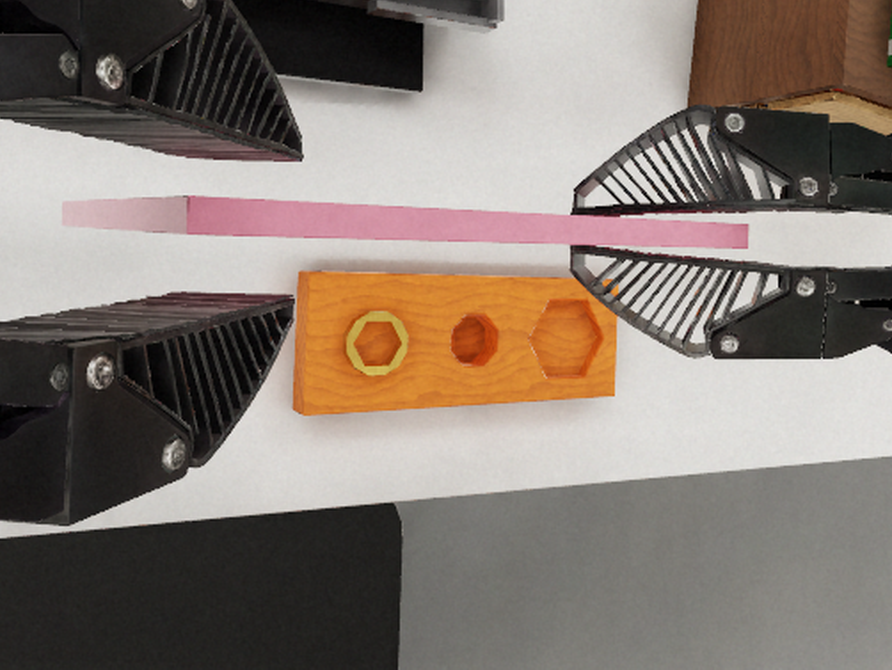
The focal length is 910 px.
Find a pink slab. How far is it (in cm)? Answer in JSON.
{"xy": [157, 215], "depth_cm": 17.6}
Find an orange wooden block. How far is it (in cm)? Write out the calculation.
Position in the image: (436, 335)
Edges: (453, 406), (457, 275)
Apparent size = √((457 − 453)² + (406 − 275)²) = 131 px
True size ≈ 6.6 cm
Distance = focal length × true size / apparent size = 910 × 6.6 / 131 = 45.8 cm
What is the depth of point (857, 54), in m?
0.469
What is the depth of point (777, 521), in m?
1.675
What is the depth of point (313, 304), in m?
0.416
